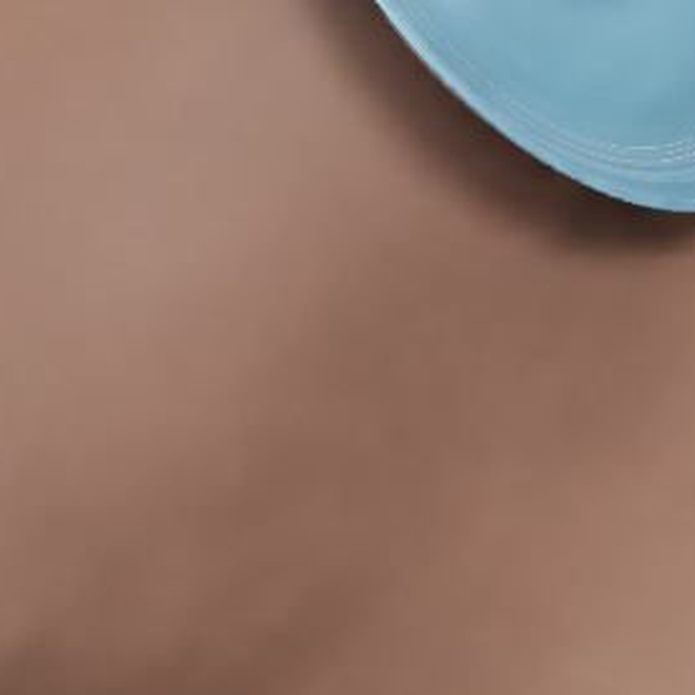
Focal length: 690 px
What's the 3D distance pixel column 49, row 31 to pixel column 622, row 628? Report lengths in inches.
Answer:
Around 10.0 inches.
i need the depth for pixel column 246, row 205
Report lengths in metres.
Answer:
Approximately 0.176 metres.
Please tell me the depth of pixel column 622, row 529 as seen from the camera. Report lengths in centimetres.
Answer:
It's 20.8 centimetres away.
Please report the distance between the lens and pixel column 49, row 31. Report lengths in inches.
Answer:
That's 6.4 inches.
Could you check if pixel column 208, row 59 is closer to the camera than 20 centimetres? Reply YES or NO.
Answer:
YES
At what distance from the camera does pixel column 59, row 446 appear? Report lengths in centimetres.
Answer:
Its depth is about 16.6 centimetres.
